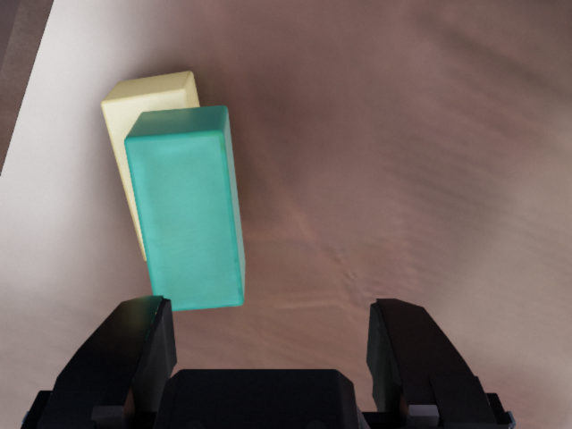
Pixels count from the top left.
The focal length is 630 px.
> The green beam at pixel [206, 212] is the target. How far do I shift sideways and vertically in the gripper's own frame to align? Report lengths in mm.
Left by 20 millimeters and up by 14 millimeters.
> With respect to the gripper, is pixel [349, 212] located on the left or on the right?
Right.
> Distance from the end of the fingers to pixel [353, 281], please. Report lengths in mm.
110 millimeters.
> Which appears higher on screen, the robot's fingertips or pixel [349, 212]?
Pixel [349, 212].
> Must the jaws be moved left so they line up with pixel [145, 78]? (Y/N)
Y.
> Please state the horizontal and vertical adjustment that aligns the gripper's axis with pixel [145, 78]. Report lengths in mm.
Left by 47 millimeters and up by 41 millimeters.
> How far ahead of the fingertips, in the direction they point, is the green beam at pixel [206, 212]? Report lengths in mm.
36 millimeters.
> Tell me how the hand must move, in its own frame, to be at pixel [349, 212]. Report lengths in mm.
Right by 30 millimeters, down by 15 millimeters and forward by 94 millimeters.
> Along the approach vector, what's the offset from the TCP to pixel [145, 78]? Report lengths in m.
0.091 meters.
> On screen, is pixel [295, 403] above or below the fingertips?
Below.
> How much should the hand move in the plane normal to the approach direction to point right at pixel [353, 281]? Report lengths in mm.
Right by 33 millimeters and down by 48 millimeters.
